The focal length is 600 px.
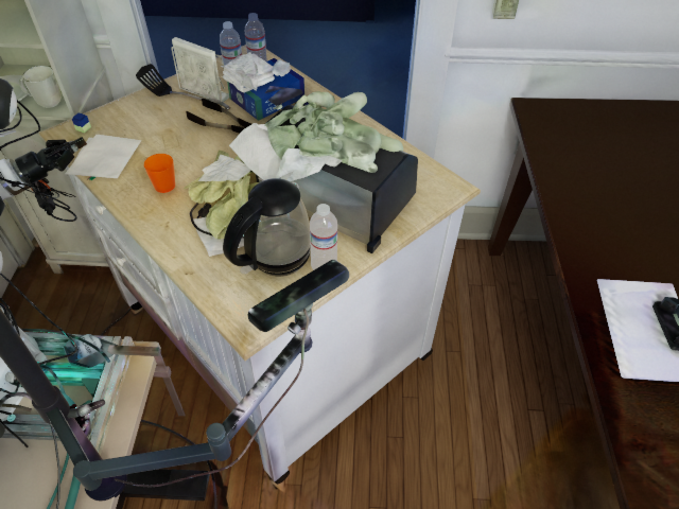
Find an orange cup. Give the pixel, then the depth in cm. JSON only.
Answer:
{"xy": [154, 168], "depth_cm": 161.7}

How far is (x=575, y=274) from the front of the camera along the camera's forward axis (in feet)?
5.351

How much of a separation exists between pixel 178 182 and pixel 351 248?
52.8 centimetres

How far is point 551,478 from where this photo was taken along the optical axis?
202.9cm

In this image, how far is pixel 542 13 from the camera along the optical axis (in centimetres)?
194.0

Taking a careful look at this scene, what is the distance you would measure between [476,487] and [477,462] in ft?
0.277

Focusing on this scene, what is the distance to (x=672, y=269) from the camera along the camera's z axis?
1.640m

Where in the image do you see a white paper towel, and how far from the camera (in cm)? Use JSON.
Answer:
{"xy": [260, 163], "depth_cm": 144.3}

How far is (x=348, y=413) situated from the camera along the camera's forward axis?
2.074 meters

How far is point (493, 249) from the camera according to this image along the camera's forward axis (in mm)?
2631

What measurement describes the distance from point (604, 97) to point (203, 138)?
4.708 ft

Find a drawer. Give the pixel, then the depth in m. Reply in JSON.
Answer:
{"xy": [129, 268], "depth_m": 1.928}

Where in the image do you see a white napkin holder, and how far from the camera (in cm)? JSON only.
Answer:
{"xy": [199, 74], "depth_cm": 185.4}

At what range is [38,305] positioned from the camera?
2493mm

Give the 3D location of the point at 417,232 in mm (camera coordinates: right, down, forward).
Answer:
(201, -56, 1542)

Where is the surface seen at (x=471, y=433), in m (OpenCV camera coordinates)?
(0.470, 0.636, 2.133)

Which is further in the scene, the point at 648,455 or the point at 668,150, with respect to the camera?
the point at 668,150

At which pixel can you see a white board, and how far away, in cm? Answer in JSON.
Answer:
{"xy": [636, 362], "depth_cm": 145.2}

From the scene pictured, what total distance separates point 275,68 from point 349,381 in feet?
3.266

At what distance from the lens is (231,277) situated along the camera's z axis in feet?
4.700

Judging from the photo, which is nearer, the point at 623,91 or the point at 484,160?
the point at 623,91

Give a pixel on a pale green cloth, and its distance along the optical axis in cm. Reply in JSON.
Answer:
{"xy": [341, 135], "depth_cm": 140.7}

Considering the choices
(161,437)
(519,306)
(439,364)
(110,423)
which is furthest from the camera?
(519,306)
